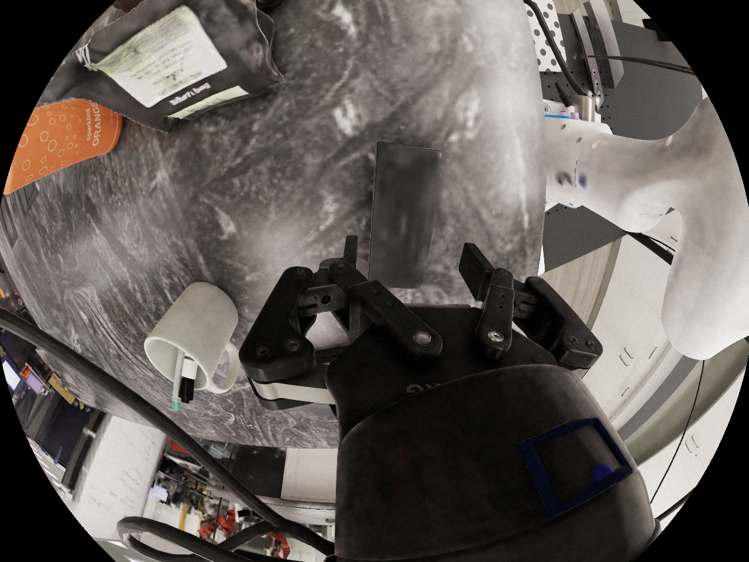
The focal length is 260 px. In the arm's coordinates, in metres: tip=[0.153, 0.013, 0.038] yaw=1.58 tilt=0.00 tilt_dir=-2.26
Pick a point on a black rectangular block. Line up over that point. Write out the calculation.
Black rectangular block: at (404, 227)
Going straight down, the gripper lands at: (402, 225)
Error right in the picture ≈ 0.002 m
Error up in the picture ≈ -0.002 m
Picture right, in the arm's axes = (cos(yaw), sin(yaw)) = (cos(1.58), sin(1.58)) = (-0.009, 1.000)
Picture up, in the arm's axes = (-sin(yaw), cos(yaw)) = (-1.000, -0.009)
Move = error right * picture right + error up * picture up = 0.002 * (-0.009, 1.000) + (-0.002) * (-1.000, -0.009) = (0.002, 0.002) m
Target = tip + move = (0.153, 0.013) + (0.002, 0.002) = (0.155, 0.015) m
Distance to move = sqrt(0.002^2 + 0.002^2) = 0.003 m
Lined up to begin with (within 0.02 m)? 0.003 < 0.02, so yes
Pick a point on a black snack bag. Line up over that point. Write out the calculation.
Black snack bag: at (235, 62)
Going straight down, the gripper lands at: (402, 225)
Error right in the picture ≈ -0.119 m
Error up in the picture ≈ 0.123 m
Picture right, in the arm's axes = (cos(yaw), sin(yaw)) = (cos(1.58), sin(1.58)) = (-0.009, 1.000)
Picture up, in the arm's axes = (-sin(yaw), cos(yaw)) = (-1.000, -0.009)
Move = error right * picture right + error up * picture up = -0.119 * (-0.009, 1.000) + 0.123 * (-1.000, -0.009) = (-0.122, -0.120) m
Target = tip + move = (0.153, 0.013) + (-0.122, -0.120) = (0.031, -0.107) m
Distance to move = sqrt((-0.122)^2 + (-0.120)^2) = 0.171 m
Lined up to begin with (within 0.02 m)? 0.171 >= 0.02, so no
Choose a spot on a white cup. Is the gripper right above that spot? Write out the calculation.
White cup: at (212, 313)
Going straight down, the gripper lands at: (402, 225)
Error right in the picture ≈ -0.186 m
Error up in the picture ≈ -0.096 m
Picture right, in the arm's axes = (cos(yaw), sin(yaw)) = (cos(1.58), sin(1.58)) = (-0.009, 1.000)
Picture up, in the arm's axes = (-sin(yaw), cos(yaw)) = (-1.000, -0.009)
Move = error right * picture right + error up * picture up = -0.186 * (-0.009, 1.000) + (-0.096) * (-1.000, -0.009) = (0.098, -0.185) m
Target = tip + move = (0.153, 0.013) + (0.098, -0.185) = (0.251, -0.172) m
Distance to move = sqrt(0.098^2 + (-0.185)^2) = 0.209 m
Lined up (within 0.02 m)? 0.209 >= 0.02, so no
